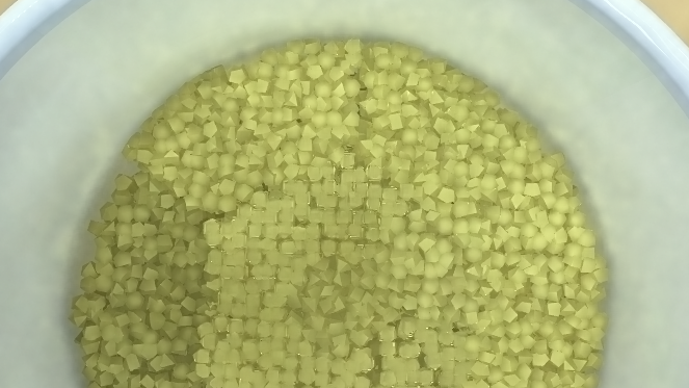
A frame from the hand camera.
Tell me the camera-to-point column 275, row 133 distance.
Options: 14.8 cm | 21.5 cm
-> 14.8 cm
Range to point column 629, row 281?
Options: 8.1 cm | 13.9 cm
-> 13.9 cm
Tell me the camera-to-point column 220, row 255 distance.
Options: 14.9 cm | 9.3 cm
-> 14.9 cm
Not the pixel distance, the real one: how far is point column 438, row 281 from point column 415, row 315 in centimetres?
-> 0.6 cm
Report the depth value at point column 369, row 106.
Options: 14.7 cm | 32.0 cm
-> 14.7 cm
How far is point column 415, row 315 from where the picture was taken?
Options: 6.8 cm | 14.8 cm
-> 14.8 cm
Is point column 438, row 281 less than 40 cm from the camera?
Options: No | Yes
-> Yes
